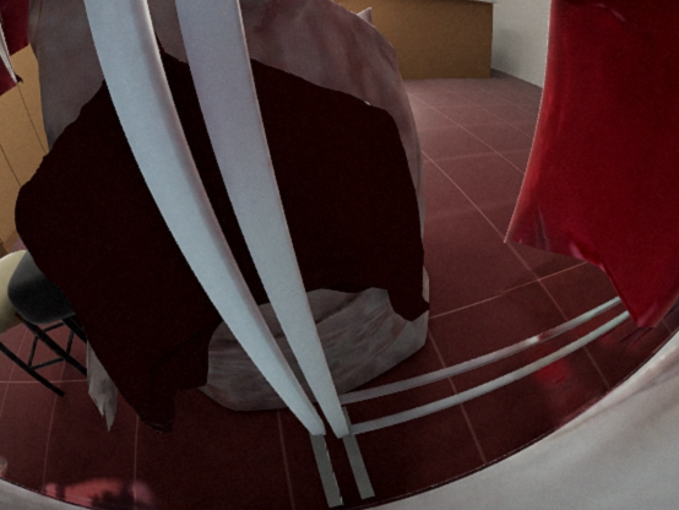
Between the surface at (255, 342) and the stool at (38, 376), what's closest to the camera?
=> surface at (255, 342)
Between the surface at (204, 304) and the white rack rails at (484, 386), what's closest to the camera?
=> surface at (204, 304)
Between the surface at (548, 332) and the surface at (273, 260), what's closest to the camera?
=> surface at (273, 260)
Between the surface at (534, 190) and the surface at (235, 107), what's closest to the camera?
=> surface at (235, 107)
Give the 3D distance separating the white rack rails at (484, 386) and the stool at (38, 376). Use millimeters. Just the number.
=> 1195
